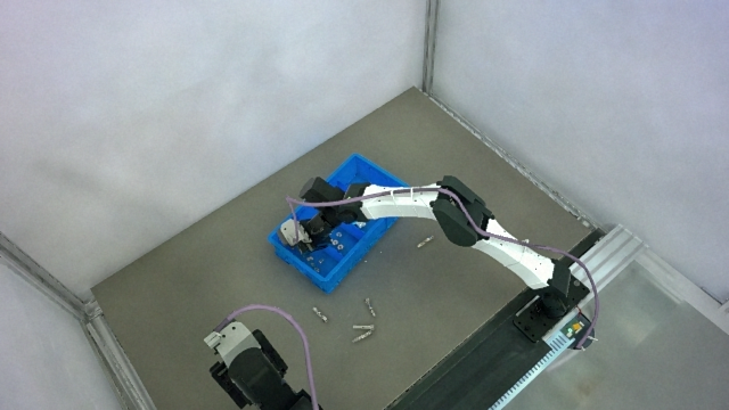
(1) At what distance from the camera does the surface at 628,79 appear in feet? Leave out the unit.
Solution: 3.7
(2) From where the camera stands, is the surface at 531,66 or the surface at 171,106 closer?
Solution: surface at 171,106
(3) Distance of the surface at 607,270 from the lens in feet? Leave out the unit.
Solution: 4.3
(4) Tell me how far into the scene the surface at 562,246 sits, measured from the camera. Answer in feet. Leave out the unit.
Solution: 4.5
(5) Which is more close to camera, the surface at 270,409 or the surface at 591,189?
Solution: surface at 270,409
